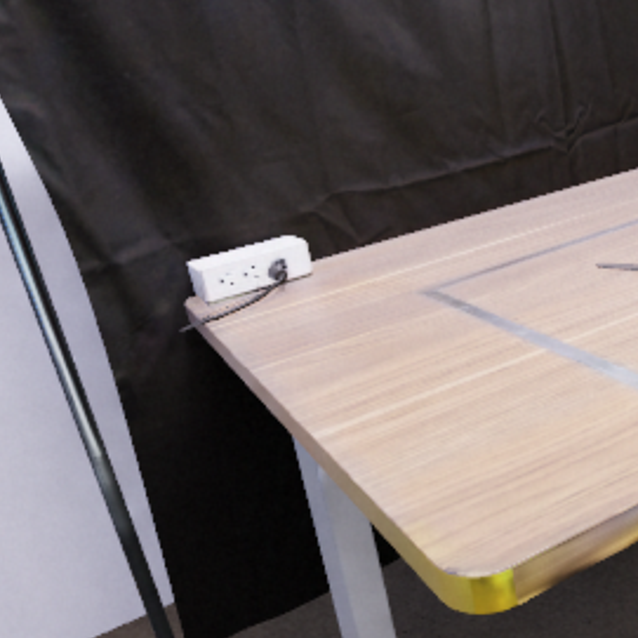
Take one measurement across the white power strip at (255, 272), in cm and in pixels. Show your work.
Actual size ≈ 14.7 cm
Edge pixels: (195, 293), (308, 255)
Size in pixels = sqrt((308 - 195)^2 + (293 - 255)^2) = 119 px
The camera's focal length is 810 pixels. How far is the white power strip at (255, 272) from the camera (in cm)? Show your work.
Depth = focal length * actual size / size in pixels = 810 * 14.7 / 119 = 100.1 cm
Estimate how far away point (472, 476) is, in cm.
50.0
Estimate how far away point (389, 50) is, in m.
1.090
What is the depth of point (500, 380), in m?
0.630
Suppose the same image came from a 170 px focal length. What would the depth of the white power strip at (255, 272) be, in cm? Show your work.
Depth = focal length * actual size / size in pixels = 170 * 14.7 / 119 = 21.0 cm
